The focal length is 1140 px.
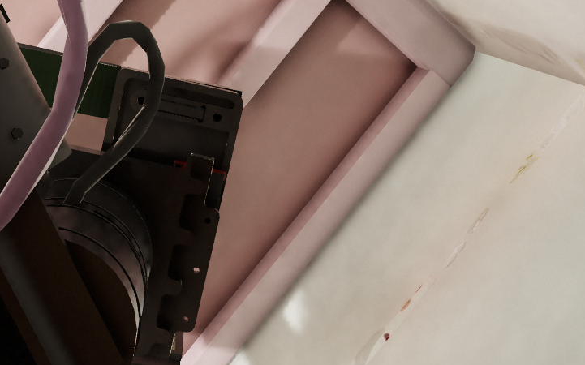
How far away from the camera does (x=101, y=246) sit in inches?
13.24

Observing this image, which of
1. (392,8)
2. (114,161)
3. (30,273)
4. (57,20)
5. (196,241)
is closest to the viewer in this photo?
(30,273)

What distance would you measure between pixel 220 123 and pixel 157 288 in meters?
0.068

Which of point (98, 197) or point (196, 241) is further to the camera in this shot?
point (196, 241)

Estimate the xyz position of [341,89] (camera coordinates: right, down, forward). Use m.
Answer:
(0.024, -0.046, 0.565)

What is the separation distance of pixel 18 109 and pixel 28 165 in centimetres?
4.9

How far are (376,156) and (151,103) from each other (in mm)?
198

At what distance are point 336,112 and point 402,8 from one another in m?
0.060

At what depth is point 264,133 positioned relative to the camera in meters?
0.557

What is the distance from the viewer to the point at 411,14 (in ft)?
1.803

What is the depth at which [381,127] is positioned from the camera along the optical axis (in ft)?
1.837

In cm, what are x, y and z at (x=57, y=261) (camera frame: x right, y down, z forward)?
(-6.7, 2.2, 32.2)

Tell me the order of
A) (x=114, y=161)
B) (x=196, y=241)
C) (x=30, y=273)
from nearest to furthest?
(x=30, y=273)
(x=114, y=161)
(x=196, y=241)

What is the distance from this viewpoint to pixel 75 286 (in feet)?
1.061

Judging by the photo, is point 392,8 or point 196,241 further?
point 392,8

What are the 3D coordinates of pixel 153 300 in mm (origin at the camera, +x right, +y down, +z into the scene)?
(-53, 45, 436)

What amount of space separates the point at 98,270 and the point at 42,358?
1.15 inches

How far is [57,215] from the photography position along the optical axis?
1.157ft

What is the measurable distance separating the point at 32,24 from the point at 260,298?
6.70 inches

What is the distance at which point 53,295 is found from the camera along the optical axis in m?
0.323

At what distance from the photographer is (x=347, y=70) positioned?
564 mm

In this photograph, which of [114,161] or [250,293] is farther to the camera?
[250,293]

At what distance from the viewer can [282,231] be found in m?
0.571
